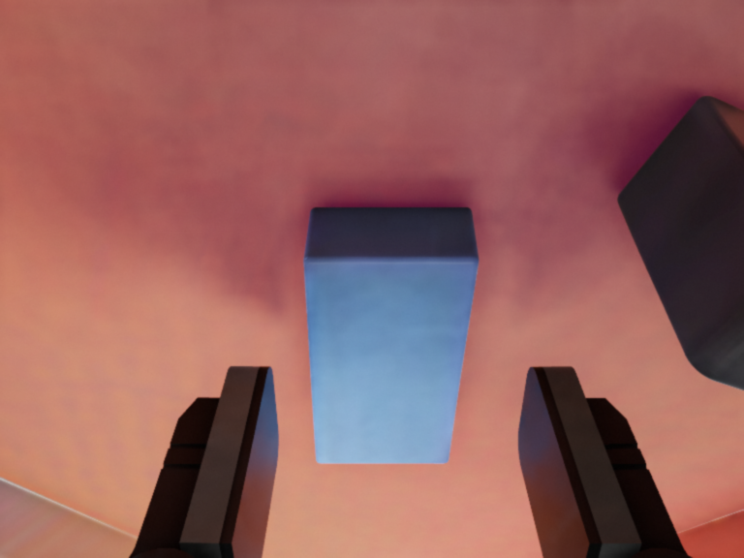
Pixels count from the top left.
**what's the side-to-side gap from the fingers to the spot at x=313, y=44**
left: 1.4 cm

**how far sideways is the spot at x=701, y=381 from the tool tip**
right: 7.1 cm

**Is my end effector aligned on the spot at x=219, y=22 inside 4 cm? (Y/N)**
N

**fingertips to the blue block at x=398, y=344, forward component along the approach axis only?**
1.5 cm

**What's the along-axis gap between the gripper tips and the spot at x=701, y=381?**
3.6 cm

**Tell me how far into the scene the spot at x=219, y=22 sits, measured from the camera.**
10.8 cm

